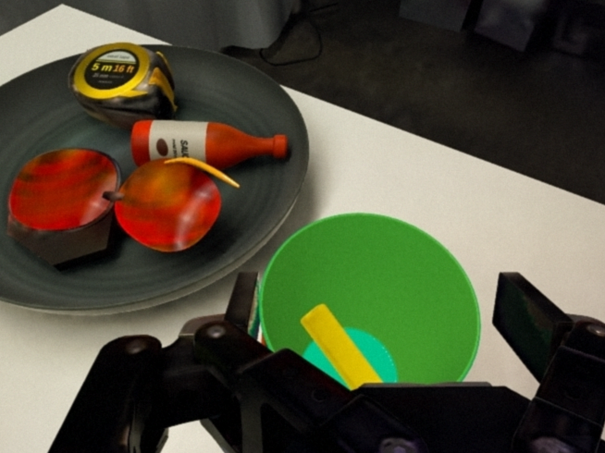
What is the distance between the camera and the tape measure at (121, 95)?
0.329 m.
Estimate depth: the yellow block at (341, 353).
0.202 m.
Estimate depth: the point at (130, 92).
0.329 m.
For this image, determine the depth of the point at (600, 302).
0.288 m.
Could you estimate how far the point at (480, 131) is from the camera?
1.542 m.
